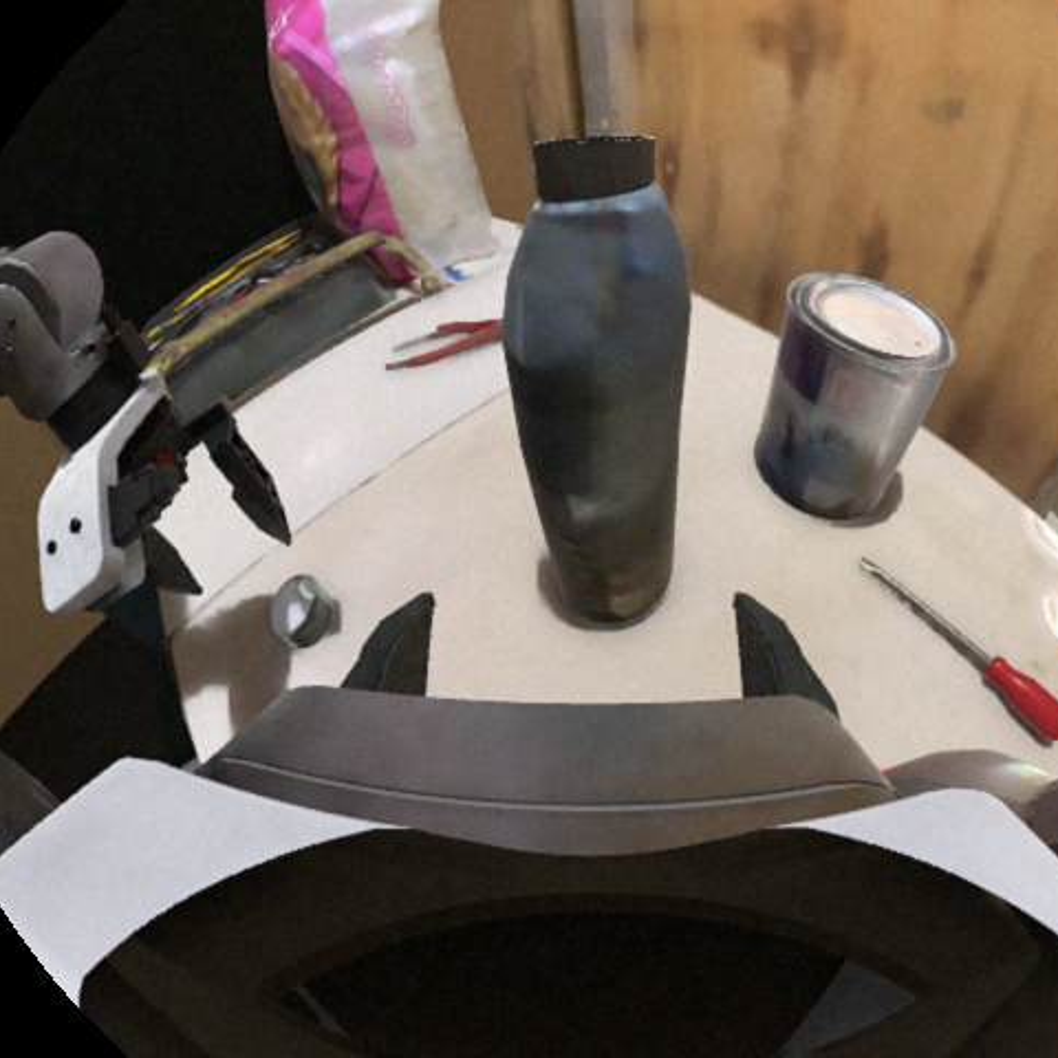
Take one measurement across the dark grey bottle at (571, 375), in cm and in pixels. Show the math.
Actual size ≈ 6.5 cm
Endpoints: (507, 371), (682, 384)
Apparent size = √((682 - 507)² + (384 - 371)²) = 175 px
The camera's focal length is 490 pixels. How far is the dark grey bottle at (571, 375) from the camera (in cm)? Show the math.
Depth = focal length × actual size / apparent size = 490 × 6.5 / 175 = 18.2 cm
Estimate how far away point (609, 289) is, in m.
0.14
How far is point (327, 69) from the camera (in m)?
0.28
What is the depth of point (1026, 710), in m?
0.20
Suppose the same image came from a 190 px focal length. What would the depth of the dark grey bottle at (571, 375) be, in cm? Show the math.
Depth = focal length × actual size / apparent size = 190 × 6.5 / 175 = 7.1 cm
